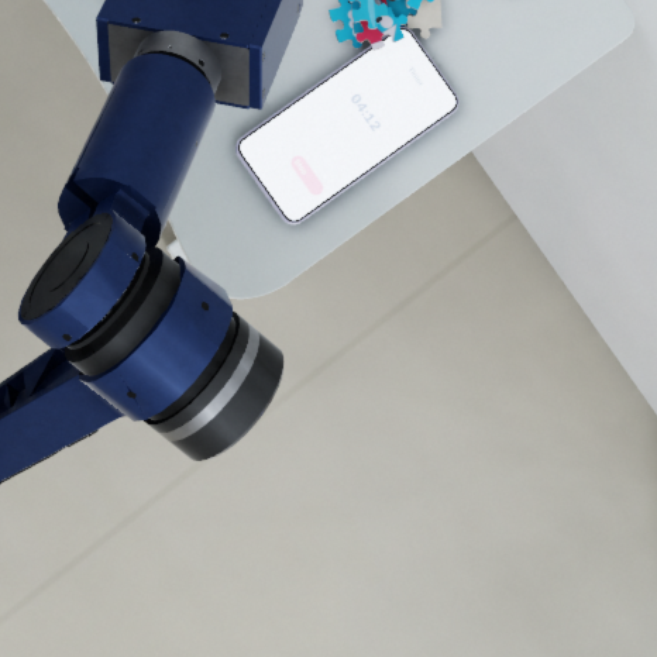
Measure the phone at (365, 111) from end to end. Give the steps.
True size ≈ 17.0 cm
Edge pixels: (259, 188), (433, 63)
Size in pixels = √((433 − 259)² + (188 − 63)²) = 214 px
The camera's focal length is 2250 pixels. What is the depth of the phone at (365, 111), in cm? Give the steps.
Distance = focal length × true size / size in pixels = 2250 × 17.0 / 214 = 178.7 cm
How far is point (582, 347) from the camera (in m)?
2.57
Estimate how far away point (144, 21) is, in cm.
106.1
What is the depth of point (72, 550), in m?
2.48
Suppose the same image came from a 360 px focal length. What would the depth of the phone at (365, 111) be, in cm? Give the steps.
Distance = focal length × true size / size in pixels = 360 × 17.0 / 214 = 28.6 cm
